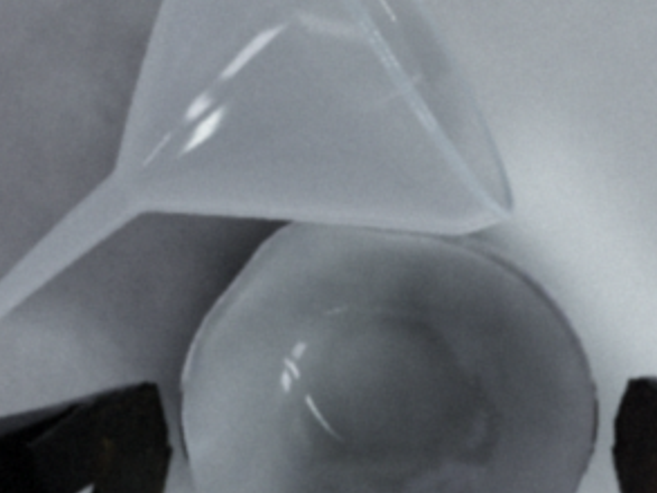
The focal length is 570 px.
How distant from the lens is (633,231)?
98 millimetres

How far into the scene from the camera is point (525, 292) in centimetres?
8.0

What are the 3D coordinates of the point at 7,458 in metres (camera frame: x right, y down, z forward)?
(-0.034, 0.021, 0.050)

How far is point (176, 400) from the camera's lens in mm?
112

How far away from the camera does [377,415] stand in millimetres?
105

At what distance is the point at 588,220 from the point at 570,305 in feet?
0.055

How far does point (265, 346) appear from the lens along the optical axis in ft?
0.323

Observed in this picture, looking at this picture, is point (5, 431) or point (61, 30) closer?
point (5, 431)

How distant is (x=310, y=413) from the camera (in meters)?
0.105

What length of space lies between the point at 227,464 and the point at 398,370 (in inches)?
1.40

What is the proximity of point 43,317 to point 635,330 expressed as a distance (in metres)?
0.123

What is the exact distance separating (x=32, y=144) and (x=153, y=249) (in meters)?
0.036

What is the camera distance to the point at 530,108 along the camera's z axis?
97 mm

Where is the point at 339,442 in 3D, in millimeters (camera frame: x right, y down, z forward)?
(2, 38, 105)

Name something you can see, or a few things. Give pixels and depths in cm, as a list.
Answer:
- whitish bowl [442,350]: 10.2 cm
- clear funnel [256,36]: 4.8 cm

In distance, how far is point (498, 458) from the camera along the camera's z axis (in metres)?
0.096
